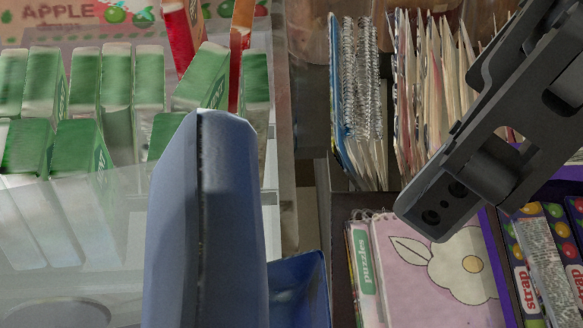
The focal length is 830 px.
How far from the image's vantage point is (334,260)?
803 mm

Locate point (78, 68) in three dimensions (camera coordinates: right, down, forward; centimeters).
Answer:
(-9.3, -4.2, 36.3)

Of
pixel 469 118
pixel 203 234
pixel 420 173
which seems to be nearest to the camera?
pixel 203 234

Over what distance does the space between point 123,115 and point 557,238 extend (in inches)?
20.29

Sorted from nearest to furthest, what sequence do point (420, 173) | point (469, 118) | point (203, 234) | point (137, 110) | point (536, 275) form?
point (203, 234) → point (469, 118) → point (420, 173) → point (137, 110) → point (536, 275)

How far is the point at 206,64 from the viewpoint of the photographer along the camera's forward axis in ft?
1.191

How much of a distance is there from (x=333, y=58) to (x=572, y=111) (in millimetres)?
708

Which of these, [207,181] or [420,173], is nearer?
[207,181]

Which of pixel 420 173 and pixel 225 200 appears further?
pixel 420 173

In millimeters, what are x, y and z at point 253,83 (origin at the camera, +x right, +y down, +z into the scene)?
(-16, -35, 358)

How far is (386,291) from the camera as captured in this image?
0.744m

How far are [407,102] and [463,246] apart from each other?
171 millimetres

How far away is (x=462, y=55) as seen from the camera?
0.937 metres

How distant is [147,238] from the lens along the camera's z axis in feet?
0.844

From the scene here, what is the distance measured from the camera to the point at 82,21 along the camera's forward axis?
1.518ft

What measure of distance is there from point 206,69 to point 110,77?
1.63 inches

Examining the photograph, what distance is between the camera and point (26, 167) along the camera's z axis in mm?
323

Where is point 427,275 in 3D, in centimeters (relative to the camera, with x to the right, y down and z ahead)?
(12.3, 10.2, 75.3)

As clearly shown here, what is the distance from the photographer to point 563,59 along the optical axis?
8.02 inches

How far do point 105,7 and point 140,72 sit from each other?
0.113 meters

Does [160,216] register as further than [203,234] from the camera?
Yes

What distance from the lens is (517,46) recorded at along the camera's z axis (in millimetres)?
243

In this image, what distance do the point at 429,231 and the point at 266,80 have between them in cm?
11.8
